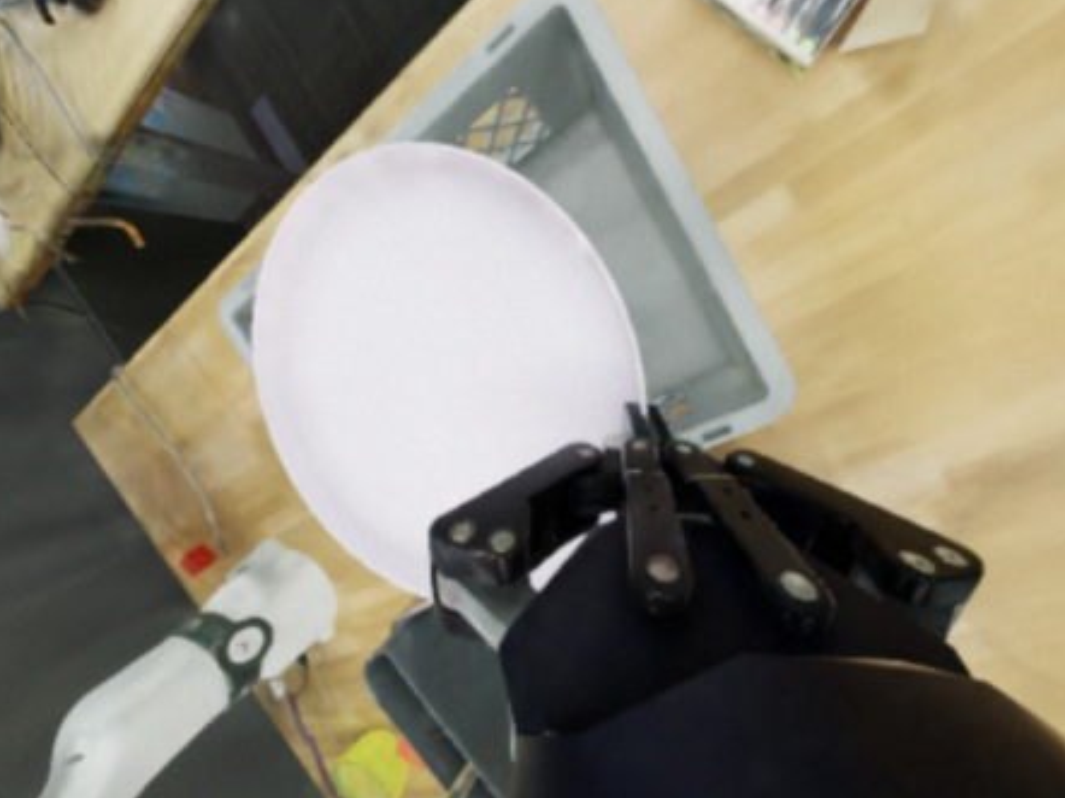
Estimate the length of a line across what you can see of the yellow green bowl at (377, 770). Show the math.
Actual size ~ 10.3 cm
Edges: (342, 757), (402, 787)
Size in the image = sqrt((402 - 342)**2 + (787 - 757)**2) = 67 px
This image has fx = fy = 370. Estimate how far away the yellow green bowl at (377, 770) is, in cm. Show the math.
Depth = focal length * actual size / size in the image = 370 * 10.3 / 67 = 56.9 cm
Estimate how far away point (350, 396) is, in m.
0.236
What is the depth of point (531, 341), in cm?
18.6
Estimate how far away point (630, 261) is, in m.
0.347
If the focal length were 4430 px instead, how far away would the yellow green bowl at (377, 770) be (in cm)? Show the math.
Depth = focal length * actual size / size in the image = 4430 * 10.3 / 67 = 681.0 cm
